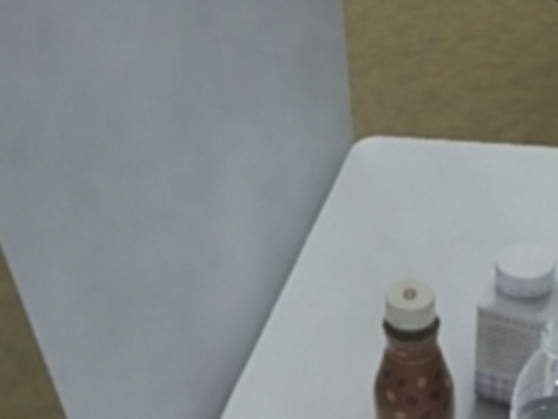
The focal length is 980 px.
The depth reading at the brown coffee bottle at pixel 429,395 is 65.4 centimeters.
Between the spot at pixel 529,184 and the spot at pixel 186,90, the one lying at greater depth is the spot at pixel 529,184.
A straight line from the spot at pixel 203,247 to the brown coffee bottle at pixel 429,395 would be 19.5 centimeters long.
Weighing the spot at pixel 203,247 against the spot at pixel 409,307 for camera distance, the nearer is the spot at pixel 409,307.
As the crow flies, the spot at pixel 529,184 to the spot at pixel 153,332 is 48.6 centimeters.
